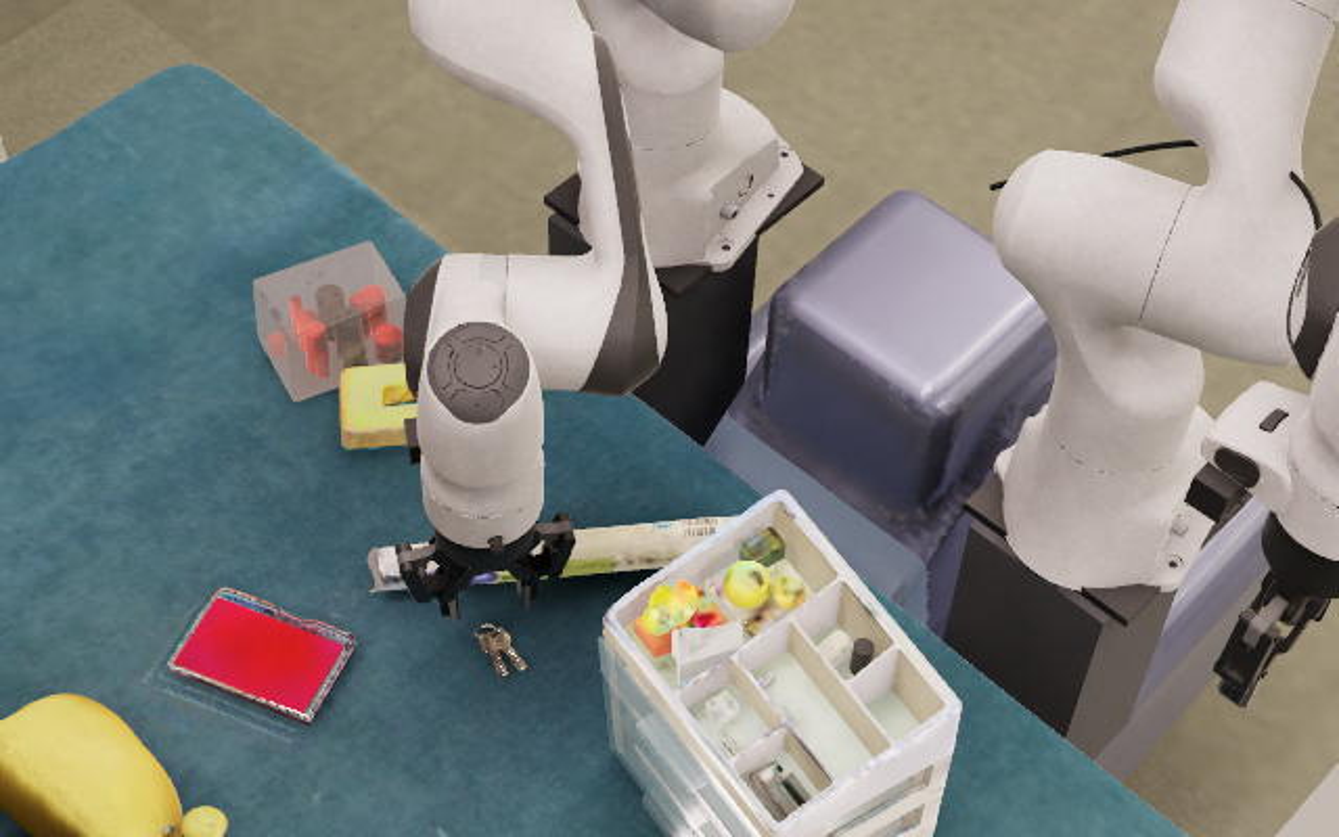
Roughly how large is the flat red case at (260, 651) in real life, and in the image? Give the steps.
Real span ≈ 12.8 cm
Endpoints: (193, 625), (336, 682)
Span in pixels = √((336 - 193)² + (682 - 625)²) = 154 px
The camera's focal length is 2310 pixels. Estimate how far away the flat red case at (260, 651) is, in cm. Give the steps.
Distance = focal length · real span / span in pixels = 2310 · 12.8 / 154 = 192.0 cm
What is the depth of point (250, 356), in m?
2.030
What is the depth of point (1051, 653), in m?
1.972
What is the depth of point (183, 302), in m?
2.066
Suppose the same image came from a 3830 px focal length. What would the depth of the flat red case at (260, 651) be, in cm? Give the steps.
Distance = focal length · real span / span in pixels = 3830 · 12.8 / 154 = 318.3 cm
